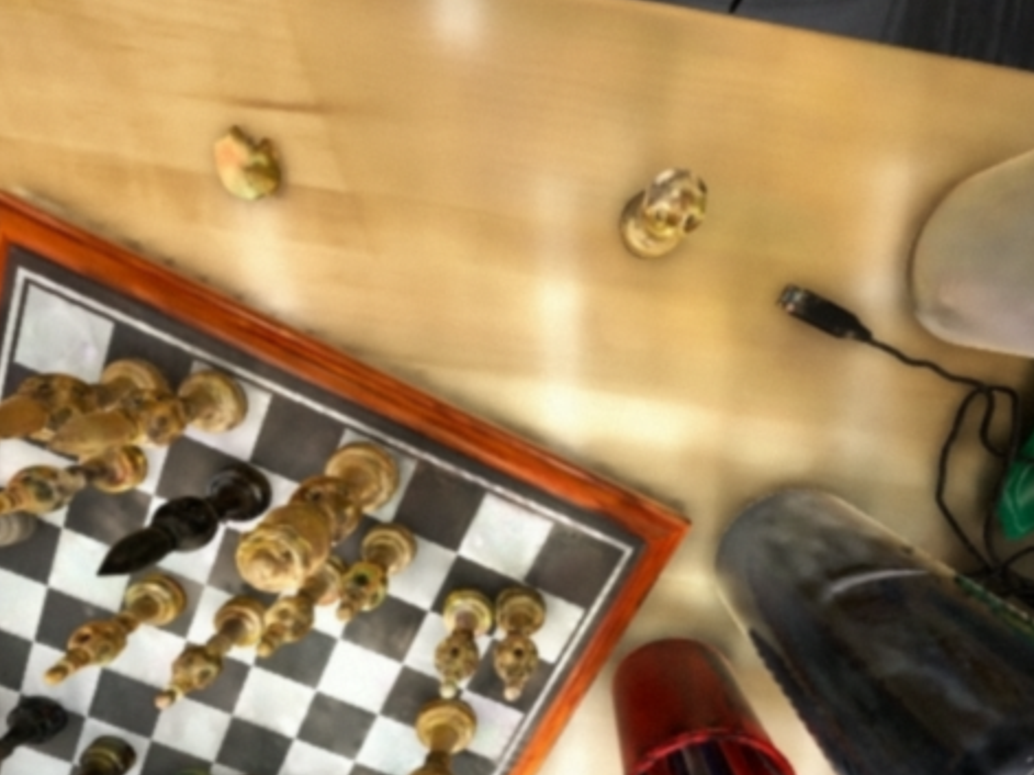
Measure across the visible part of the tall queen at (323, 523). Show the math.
Actual size ≈ 2.7 cm
Edge pixels: (294, 493), (341, 542)
Apparent size = √((341 − 294)² + (542 − 493)²) = 68 px
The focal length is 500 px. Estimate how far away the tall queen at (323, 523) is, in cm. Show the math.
Distance = focal length × actual size ÷ apparent size = 500 × 2.7 ÷ 68 = 19.9 cm
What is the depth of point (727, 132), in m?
0.237
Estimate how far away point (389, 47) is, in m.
0.228
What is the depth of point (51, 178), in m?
0.243
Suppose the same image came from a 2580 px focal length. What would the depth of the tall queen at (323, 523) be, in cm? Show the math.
Distance = focal length × actual size ÷ apparent size = 2580 × 2.7 ÷ 68 = 102.4 cm
